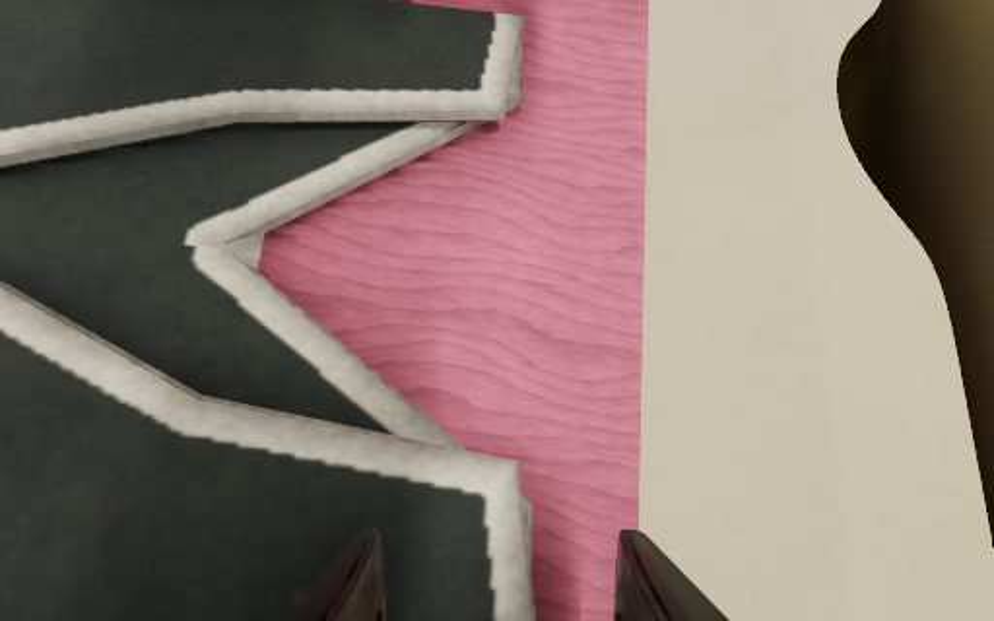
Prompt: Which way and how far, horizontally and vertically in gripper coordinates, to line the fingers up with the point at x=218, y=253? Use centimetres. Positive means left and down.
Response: [6.3, -4.0]

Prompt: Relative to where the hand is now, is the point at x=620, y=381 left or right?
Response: right

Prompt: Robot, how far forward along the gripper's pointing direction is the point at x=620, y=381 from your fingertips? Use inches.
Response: 1.8

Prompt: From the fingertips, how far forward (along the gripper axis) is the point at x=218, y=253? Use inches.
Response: 2.0

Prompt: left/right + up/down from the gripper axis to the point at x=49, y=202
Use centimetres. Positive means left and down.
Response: [10.1, -5.1]

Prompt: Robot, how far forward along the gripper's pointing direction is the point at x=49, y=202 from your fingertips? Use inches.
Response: 2.1

